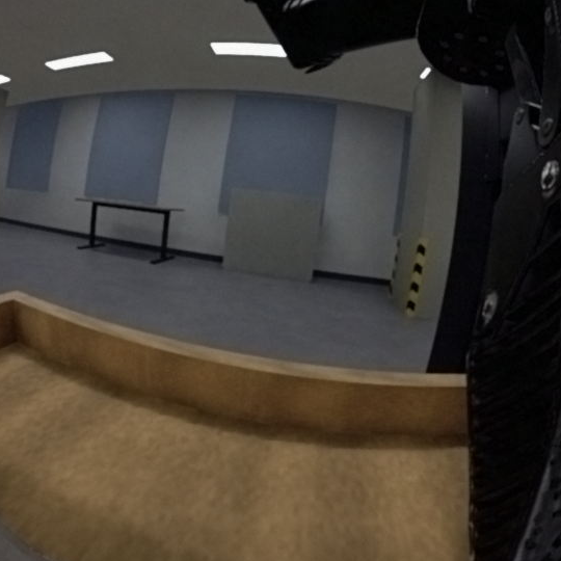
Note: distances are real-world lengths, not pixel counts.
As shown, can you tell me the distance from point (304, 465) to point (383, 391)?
0.028 metres

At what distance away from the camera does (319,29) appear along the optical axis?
222 millimetres

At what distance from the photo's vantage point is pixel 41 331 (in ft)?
0.292

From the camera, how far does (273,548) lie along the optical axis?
44 mm

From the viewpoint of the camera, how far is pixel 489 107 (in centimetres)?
44.6

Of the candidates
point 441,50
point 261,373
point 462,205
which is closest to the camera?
point 261,373

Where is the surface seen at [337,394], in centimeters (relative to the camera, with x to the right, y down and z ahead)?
(1.5, 3.0, 8.0)

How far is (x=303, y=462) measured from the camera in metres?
0.069

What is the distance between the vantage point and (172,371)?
0.276ft

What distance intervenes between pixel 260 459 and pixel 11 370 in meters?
0.082

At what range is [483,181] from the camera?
0.524m

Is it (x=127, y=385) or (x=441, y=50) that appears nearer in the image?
(x=127, y=385)

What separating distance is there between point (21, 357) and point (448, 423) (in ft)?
0.454

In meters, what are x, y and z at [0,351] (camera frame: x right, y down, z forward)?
(-0.099, 0.029, 0.081)

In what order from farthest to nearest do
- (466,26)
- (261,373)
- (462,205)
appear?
(462,205)
(466,26)
(261,373)

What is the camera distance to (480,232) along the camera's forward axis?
0.537 m

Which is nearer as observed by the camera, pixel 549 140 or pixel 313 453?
pixel 549 140

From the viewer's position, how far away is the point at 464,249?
0.603m

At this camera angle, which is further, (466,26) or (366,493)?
(466,26)

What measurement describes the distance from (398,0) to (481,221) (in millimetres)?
503

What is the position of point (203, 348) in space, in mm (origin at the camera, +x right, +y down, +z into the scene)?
(-22, 20, 89)

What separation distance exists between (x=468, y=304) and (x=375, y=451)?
23.84 inches
